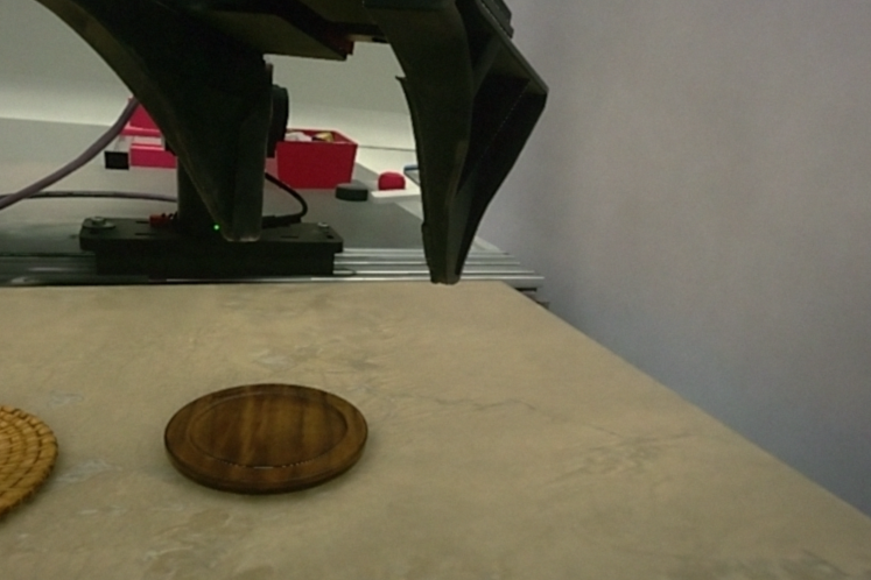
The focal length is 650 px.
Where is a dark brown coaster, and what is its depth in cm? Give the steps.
Position in the image: (288, 450)
Opposite edges: (163, 439), (368, 439)
Apparent span = 368 − 163 = 205 px
Real span ≈ 8.8 cm
Depth = focal length × real span / apparent span = 650 × 8.8 / 205 = 27.9 cm
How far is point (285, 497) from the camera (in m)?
0.26
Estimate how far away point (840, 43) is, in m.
0.35
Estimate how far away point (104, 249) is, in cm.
47.8
